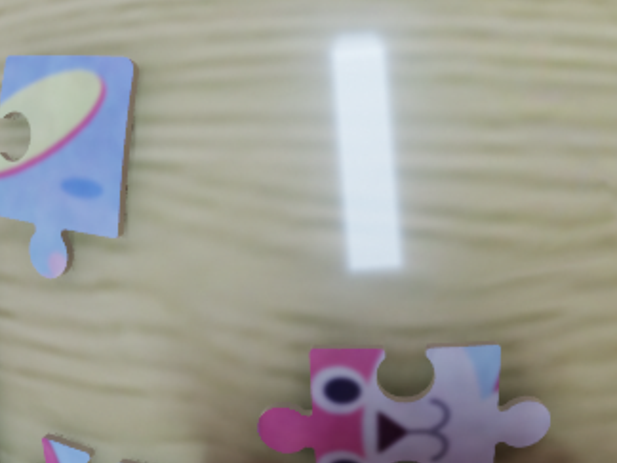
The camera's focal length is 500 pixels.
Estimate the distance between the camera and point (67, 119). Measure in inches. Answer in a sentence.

It's roughly 3.1 inches from the lens.

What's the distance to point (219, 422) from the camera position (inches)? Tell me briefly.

Roughly 3.3 inches.

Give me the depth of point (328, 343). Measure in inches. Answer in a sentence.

It's roughly 3.2 inches from the lens.

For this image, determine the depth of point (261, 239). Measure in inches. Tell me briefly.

3.1 inches or so.

